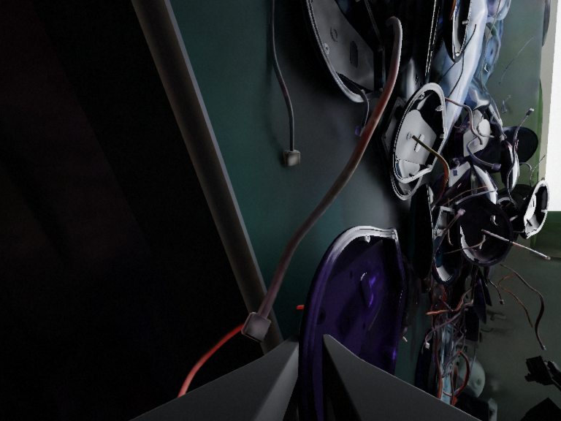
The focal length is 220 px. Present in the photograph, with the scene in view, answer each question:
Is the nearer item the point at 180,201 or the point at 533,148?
the point at 533,148

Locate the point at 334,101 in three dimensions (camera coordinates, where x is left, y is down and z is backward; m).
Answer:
(-0.044, -0.082, -0.159)

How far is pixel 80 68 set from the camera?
0.675 m

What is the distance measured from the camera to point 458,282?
419 mm

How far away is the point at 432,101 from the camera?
0.200 metres

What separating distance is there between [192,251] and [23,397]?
46.5cm

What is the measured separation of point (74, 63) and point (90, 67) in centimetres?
3.0

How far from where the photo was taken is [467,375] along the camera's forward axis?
304 mm

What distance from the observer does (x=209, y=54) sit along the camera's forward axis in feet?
0.320

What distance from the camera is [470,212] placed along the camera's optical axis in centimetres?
30.9

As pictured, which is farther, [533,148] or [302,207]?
[533,148]

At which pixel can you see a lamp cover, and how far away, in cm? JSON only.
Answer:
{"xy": [352, 39], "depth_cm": 17.1}

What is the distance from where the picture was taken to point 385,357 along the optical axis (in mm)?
119

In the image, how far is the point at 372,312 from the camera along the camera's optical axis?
12.9 cm

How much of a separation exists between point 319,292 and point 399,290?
104 millimetres

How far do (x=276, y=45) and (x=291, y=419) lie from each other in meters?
0.161

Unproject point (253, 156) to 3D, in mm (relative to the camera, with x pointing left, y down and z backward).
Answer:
(11, -26, -112)

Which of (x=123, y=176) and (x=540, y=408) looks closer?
(x=540, y=408)
